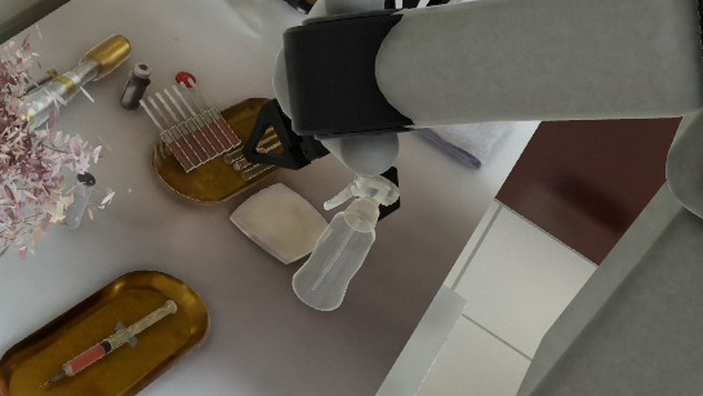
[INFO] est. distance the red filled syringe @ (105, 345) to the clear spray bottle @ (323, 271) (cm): 21.2
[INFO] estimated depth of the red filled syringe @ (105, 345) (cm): 99.7
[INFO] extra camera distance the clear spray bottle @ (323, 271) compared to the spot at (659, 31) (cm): 48.1
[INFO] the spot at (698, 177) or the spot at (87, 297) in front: spot at (698, 177)
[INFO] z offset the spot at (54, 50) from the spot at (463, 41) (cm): 57.1
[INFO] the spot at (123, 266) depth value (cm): 108.4
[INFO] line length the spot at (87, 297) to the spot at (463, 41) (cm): 48.5
